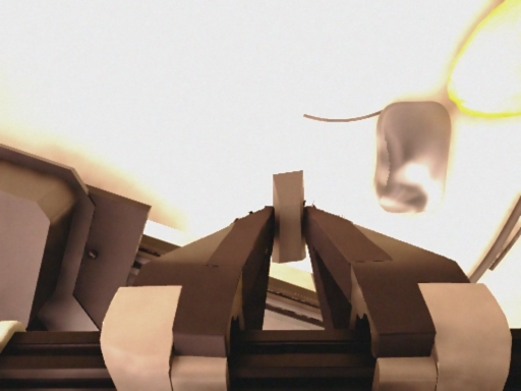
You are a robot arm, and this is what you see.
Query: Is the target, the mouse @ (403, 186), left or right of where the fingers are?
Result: right
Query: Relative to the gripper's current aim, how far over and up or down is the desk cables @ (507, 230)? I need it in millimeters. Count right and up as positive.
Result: (+215, -126)
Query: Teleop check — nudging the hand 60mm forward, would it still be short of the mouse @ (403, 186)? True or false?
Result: True
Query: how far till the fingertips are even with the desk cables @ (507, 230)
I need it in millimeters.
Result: 167
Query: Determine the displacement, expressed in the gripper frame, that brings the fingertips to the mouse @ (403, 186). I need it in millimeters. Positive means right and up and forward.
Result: (+101, -67, +144)
